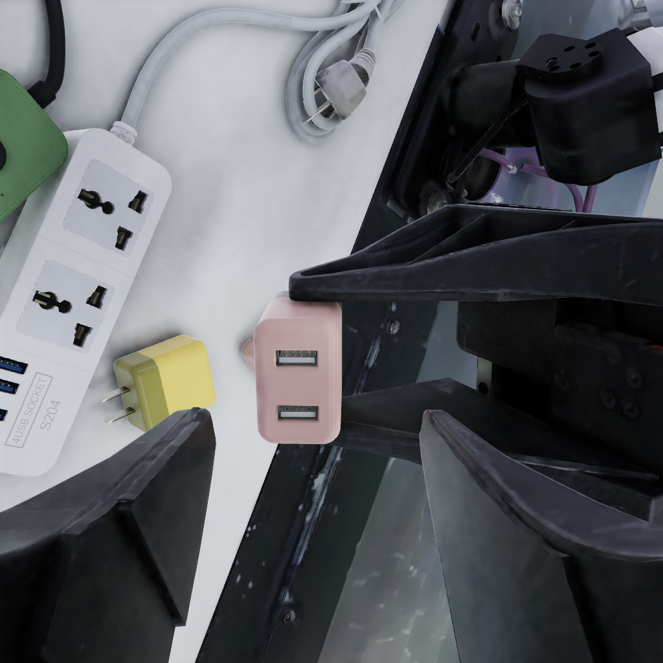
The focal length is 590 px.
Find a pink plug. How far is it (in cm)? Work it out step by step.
Position in the image: (300, 390)
Endpoints: (297, 301), (297, 443)
Size in the image = 443 - 301 = 142 px
True size ≈ 4.6 cm
Depth = focal length * true size / size in the image = 590 * 4.6 / 142 = 19.1 cm
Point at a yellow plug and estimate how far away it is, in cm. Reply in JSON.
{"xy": [188, 379], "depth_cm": 32.9}
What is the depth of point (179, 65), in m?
0.32
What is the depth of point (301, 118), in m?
0.37
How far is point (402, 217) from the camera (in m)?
0.49
